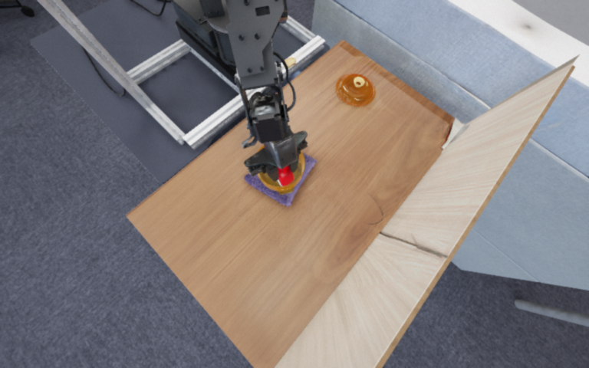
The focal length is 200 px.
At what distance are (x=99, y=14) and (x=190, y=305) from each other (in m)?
1.062

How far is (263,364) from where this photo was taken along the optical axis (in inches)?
11.61

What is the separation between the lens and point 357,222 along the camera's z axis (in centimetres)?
36.4

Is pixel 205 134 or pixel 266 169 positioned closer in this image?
pixel 266 169

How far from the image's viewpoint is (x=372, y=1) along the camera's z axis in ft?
1.585

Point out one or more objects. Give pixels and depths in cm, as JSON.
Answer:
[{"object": "transparent orange lid", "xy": [357, 90], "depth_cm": 43.4}]

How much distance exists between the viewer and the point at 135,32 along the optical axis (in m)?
0.492

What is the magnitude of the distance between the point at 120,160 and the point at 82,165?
0.194 m

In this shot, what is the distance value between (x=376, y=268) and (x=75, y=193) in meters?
1.466

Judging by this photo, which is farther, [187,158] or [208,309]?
[187,158]

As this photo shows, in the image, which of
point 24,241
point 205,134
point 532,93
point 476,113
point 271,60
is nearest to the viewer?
point 271,60

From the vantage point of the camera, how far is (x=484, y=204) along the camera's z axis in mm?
190

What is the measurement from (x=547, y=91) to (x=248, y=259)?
46.0cm

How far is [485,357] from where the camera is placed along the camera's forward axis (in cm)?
92.4

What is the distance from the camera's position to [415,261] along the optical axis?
20.6 centimetres

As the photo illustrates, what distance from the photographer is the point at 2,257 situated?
37.18 inches

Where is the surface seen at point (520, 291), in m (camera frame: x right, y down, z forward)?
(1.132, 0.540, 1.016)

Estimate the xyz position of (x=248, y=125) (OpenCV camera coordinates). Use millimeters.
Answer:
(-49, -62, 214)
